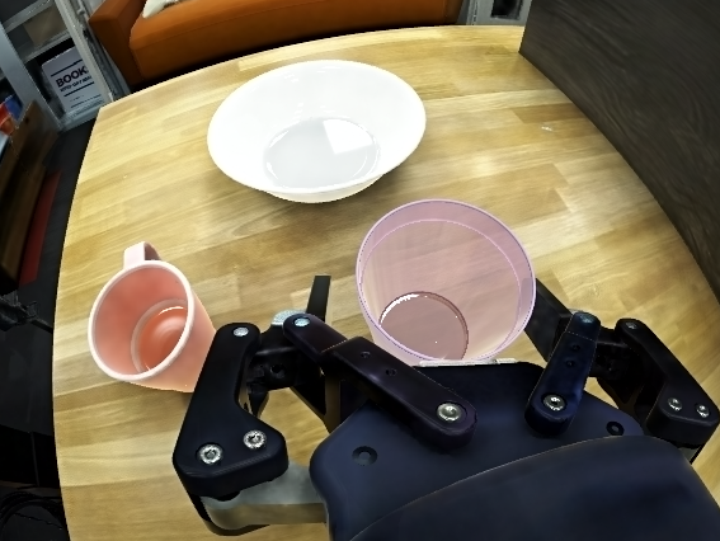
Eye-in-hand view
Measure the straight-line distance from the purple cup at (424, 285) to the white bowl at (373, 131).
5.8in
Measure the straight-line distance from pixel (65, 399) to the white crumpled cloth at (151, 6).
75.2in
Measure the straight-line distance from the pink mug at (164, 315) to pixel (104, 130).
11.6in
Measure the straight-line distance from pixel (18, 446) to pixel (553, 46).
32.3in
Measure the straight-line distance from pixel (175, 254) to pixel (260, 310).
3.3in
